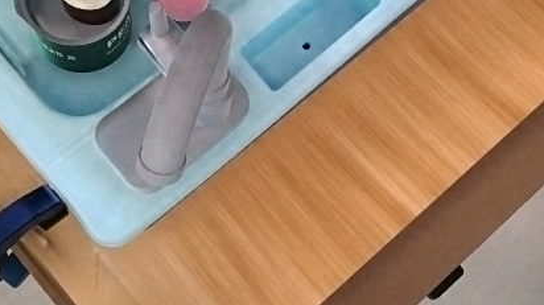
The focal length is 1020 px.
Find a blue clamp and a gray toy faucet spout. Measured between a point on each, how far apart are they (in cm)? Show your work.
Blue clamp: pixel (7, 233), depth ≈ 61.1 cm
Gray toy faucet spout: pixel (202, 46), depth ≈ 45.2 cm
Difference across the image ≈ 17.1 cm
Depth difference = 61.1 − 45.2 = 15.9 cm
Straight-line distance = √(difference across the image² + depth difference²) = √(17.1² + 15.9²) = 23.3 cm
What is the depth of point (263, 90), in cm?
61.7
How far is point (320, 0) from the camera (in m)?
0.675
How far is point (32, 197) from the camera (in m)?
0.629
